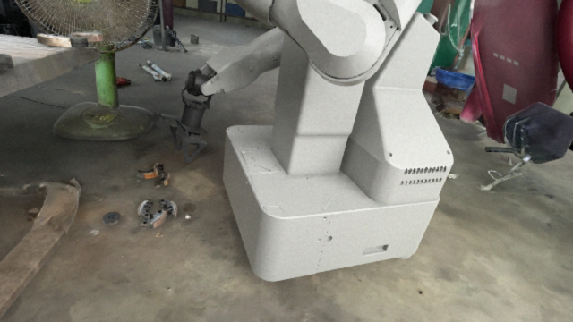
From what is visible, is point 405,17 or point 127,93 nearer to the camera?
point 405,17

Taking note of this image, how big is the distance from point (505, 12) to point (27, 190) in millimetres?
2118

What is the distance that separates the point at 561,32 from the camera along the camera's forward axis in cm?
144.8

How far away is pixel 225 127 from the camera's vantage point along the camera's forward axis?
1620 mm

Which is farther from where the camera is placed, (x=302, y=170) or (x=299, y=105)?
(x=302, y=170)

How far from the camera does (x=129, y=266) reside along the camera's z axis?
29.86 inches

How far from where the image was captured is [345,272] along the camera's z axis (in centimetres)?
84.9

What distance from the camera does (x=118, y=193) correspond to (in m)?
1.004

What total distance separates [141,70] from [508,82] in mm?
2405

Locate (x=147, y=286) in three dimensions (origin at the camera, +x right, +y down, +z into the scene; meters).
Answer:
(-0.326, 0.294, 0.718)

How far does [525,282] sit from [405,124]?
2.092 feet

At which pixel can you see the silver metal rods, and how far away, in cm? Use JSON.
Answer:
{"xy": [163, 75], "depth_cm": 221.7}

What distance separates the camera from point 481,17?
5.024ft

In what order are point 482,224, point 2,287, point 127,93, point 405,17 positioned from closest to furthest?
point 405,17 → point 2,287 → point 482,224 → point 127,93

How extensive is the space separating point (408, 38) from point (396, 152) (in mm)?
295

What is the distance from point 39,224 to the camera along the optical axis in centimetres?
80.1

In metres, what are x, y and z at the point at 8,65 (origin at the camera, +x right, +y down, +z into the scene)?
(-0.409, -0.140, 0.451)

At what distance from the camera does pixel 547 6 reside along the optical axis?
59.57 inches
